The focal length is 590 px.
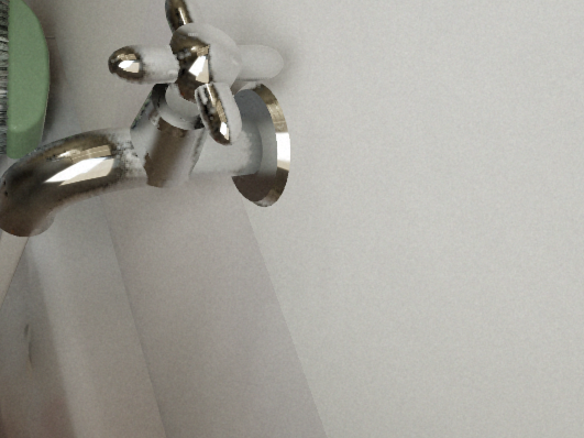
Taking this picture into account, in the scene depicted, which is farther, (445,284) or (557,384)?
(445,284)

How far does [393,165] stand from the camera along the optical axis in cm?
16.0

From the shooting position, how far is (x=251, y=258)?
24.0cm

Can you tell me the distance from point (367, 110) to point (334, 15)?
3.1 cm

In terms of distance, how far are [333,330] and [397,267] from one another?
43 millimetres

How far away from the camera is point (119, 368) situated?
388 mm

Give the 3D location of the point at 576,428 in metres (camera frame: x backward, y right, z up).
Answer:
(-0.124, 0.060, -0.044)

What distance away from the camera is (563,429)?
0.416 feet

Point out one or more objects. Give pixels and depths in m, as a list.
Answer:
- green brush (19,55): 0.412 m
- tap handle (207,92): 0.154 m

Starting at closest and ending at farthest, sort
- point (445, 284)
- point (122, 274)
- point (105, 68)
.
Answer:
1. point (445, 284)
2. point (105, 68)
3. point (122, 274)

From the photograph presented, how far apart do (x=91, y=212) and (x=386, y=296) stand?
311mm

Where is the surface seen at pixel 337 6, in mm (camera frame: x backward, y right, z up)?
(-170, 13, 61)

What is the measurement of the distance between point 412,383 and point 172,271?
7.39 inches

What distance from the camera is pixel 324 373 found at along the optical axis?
20.5cm

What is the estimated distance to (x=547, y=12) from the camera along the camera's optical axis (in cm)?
11.6

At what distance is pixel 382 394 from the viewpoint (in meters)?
0.18

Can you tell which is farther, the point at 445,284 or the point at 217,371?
the point at 217,371

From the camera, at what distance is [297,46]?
7.47 inches
